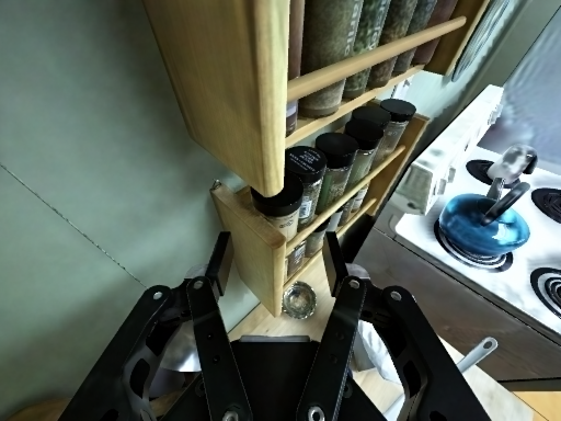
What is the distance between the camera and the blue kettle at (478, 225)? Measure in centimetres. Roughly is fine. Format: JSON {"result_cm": 59}
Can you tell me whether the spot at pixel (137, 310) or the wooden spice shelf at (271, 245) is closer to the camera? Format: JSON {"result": "spot at pixel (137, 310)"}
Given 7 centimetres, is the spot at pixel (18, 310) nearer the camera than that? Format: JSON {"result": false}
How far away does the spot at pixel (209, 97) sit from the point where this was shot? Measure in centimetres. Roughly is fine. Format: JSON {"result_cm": 11}
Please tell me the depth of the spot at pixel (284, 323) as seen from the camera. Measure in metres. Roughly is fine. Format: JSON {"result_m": 0.52}
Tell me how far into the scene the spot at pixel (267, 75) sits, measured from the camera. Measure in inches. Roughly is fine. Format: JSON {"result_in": 3}
